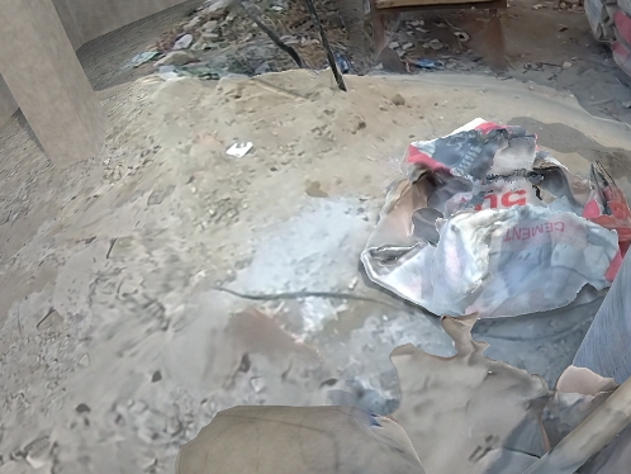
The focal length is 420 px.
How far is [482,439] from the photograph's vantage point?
1.262 ft

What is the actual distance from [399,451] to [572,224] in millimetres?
550

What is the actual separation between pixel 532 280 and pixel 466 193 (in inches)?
8.73

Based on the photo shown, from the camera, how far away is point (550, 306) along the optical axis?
0.642m

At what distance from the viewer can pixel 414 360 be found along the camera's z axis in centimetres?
36.0

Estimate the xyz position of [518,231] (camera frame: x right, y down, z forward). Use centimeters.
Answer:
(33.9, -0.7, 63.5)

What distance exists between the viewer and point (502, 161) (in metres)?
0.830

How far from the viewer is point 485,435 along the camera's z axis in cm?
38.5

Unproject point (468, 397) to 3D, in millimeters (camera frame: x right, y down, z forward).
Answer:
(147, 156, 364)

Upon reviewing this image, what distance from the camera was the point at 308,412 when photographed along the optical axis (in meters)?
0.312

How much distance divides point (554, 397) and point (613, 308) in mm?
158

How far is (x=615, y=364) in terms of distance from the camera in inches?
15.09

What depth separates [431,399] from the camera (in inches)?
14.61

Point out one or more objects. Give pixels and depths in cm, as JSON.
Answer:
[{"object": "crumpled cement bag", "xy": [553, 250], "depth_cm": 63.2}]

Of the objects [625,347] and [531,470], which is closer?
[531,470]

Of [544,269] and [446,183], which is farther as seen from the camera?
[446,183]

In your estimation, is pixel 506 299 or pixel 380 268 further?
pixel 380 268

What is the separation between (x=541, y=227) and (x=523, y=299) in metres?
0.126
